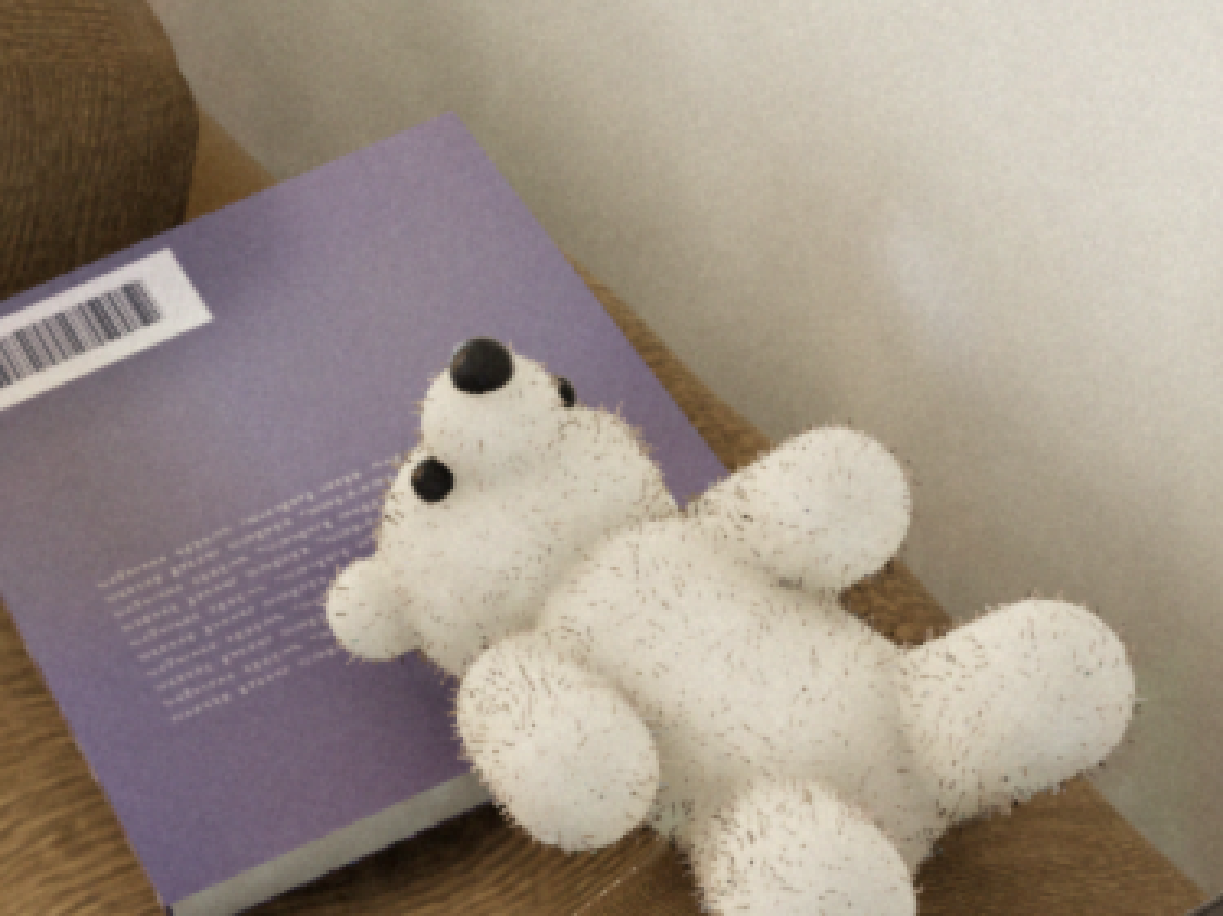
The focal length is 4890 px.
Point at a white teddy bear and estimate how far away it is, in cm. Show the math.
Pixel: (745, 754)
Edges: (417, 446), (977, 820)
Apparent size = sqrt((977 - 417)**2 + (820 - 446)**2) = 673 px
Physical size ~ 14.1 cm
Distance = focal length * physical size / apparent size = 4890 * 14.1 / 673 = 102.5 cm
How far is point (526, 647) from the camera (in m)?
1.00
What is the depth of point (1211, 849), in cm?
123.0
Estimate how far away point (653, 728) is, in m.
0.99
